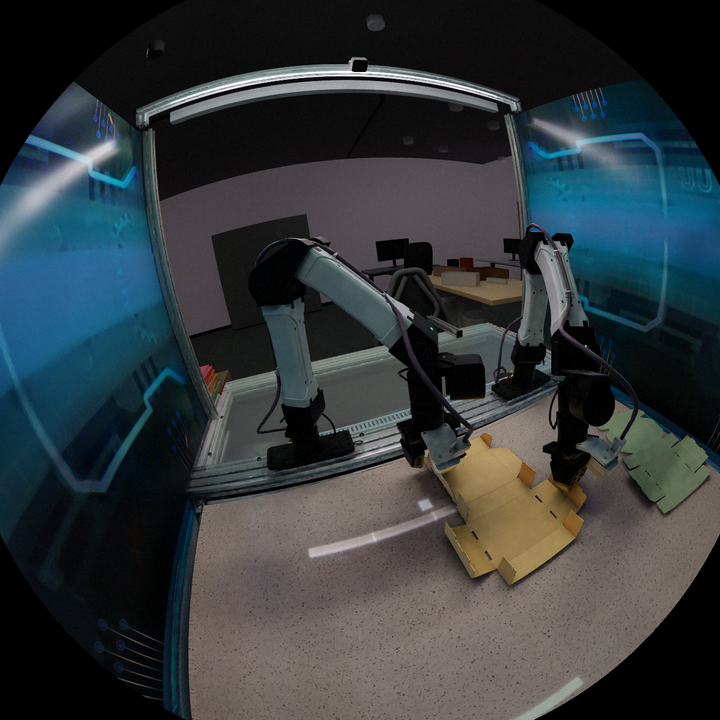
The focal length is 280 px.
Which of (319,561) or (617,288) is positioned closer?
(319,561)

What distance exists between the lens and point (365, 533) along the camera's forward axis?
1.323 ft

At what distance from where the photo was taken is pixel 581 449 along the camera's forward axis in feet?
1.04

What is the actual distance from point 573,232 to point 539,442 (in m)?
0.69

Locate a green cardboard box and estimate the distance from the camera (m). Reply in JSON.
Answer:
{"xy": [654, 455], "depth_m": 0.341}

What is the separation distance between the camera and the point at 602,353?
0.65 m

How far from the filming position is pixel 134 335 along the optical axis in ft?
1.49

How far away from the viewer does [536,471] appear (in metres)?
0.44

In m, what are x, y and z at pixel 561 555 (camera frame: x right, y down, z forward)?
(0.317, 0.307, 0.272)

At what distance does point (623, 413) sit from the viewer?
493 mm

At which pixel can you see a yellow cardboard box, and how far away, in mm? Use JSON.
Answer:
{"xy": [494, 517], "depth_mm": 376}

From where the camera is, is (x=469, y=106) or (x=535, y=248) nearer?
(x=535, y=248)

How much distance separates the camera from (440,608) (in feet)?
0.85

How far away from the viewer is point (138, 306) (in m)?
0.48

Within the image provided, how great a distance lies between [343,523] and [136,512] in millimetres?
374

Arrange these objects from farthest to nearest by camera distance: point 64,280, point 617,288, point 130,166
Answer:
1. point 617,288
2. point 130,166
3. point 64,280

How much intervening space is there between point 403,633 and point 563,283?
59.0cm

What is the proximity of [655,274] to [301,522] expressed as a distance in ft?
3.41

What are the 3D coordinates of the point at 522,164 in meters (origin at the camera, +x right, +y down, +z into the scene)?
(0.602, -0.725, 0.715)
